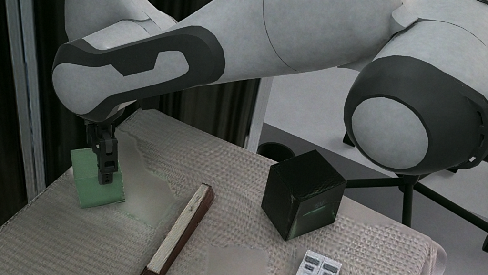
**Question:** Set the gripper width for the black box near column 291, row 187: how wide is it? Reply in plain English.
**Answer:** The real width of the black box near column 291, row 187 is about 14.9 centimetres.

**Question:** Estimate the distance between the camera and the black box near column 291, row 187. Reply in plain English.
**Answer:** The black box near column 291, row 187 is at a depth of 99.3 centimetres.

